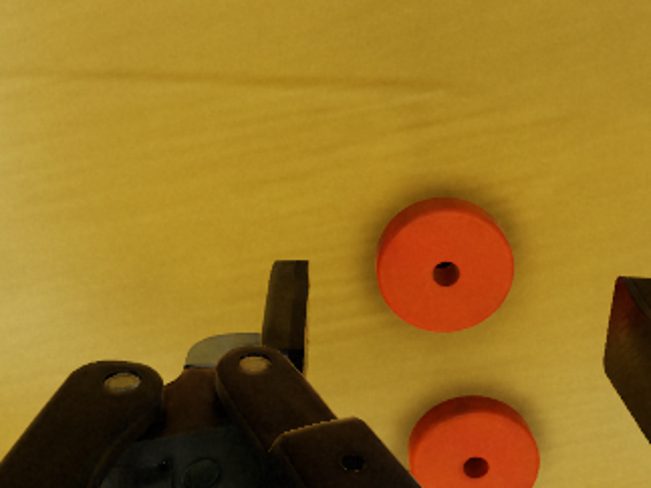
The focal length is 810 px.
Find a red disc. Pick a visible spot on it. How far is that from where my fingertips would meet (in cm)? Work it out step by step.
Where the fingertips would meet: at (452, 301), depth ~ 16.9 cm
Red disc: at (436, 228), depth ~ 21.1 cm
Ahead = object depth - fingertip depth = 21.1 - 16.9 = 4.2 cm
Right of the fingertips ~ 0.3 cm
Down from the fingertips ~ -1.1 cm
Straight-line distance = sqrt(ahead**2 + right**2 + down**2) = sqrt(4.2**2 + 0.3**2 + (-1.1)**2) = 4.4 cm
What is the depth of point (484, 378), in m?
0.235
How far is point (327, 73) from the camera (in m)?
0.210
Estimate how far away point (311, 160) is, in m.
0.217
